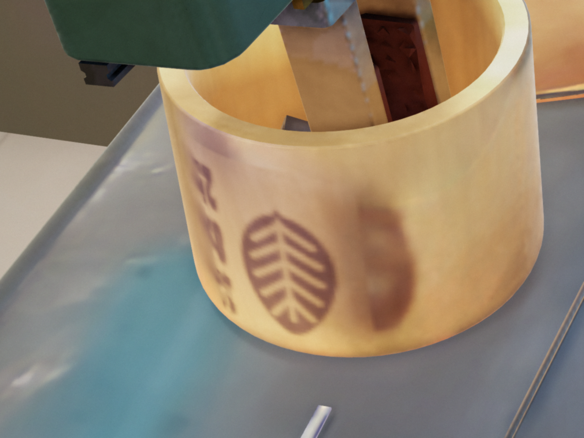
- the surface at 209,22 ↔ the small white strip at 317,424 distance (inches): 5
- additional distance the surface at 534,204 beyond the surface at 209,22 (inches): 4
- the small white strip at 317,424 camera depth (inches): 19
- the surface at 372,337 range from camera (inches): 19
